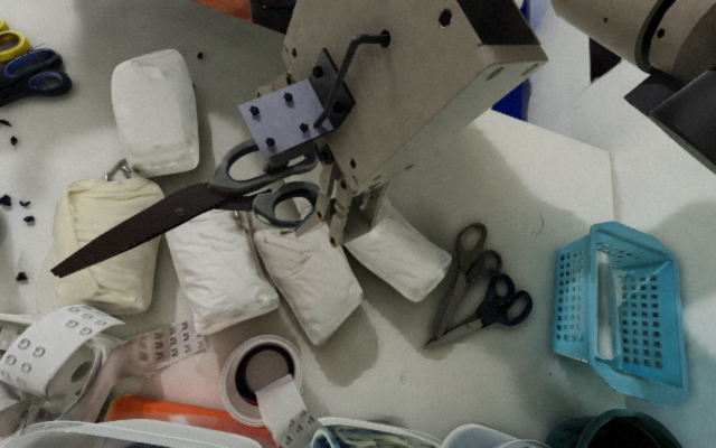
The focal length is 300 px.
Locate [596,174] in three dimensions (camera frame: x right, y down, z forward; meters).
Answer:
(0.487, -0.101, 0.608)

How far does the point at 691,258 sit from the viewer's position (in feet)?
1.506

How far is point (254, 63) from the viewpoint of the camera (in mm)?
510

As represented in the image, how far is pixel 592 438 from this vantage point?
37.7cm

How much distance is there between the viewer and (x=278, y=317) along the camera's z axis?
405mm

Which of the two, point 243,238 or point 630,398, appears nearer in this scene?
point 243,238

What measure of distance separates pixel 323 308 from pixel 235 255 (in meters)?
0.121

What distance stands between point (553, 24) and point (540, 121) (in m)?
0.359

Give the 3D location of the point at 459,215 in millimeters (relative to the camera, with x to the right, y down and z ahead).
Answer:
(173, -14, 511)

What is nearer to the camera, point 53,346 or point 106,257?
point 106,257

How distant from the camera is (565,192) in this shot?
577 millimetres

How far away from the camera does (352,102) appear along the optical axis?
0.396ft

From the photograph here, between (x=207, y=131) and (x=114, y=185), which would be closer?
(x=114, y=185)

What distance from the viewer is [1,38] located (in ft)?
1.388

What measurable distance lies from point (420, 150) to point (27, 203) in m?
0.509

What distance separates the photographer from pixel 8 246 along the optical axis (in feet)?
1.190

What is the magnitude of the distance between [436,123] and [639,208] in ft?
2.192
